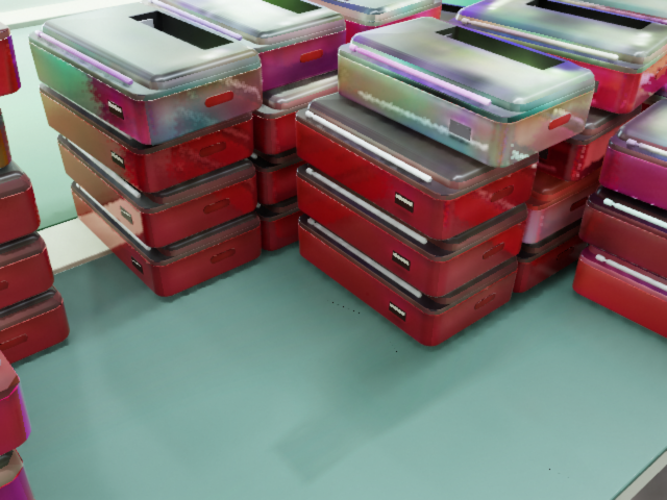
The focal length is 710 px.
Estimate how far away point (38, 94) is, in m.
0.635
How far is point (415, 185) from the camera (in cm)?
32.0
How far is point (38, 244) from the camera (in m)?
0.327
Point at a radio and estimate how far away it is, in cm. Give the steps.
Position in the image: (417, 63)
Edge pixels: (338, 50), (582, 131)
Apparent size = sqrt((582 - 338)^2 + (131 - 50)^2) = 257 px
True size: about 12.6 cm
Distance from the camera = focal length * true size / apparent size = 710 * 12.6 / 257 = 34.8 cm
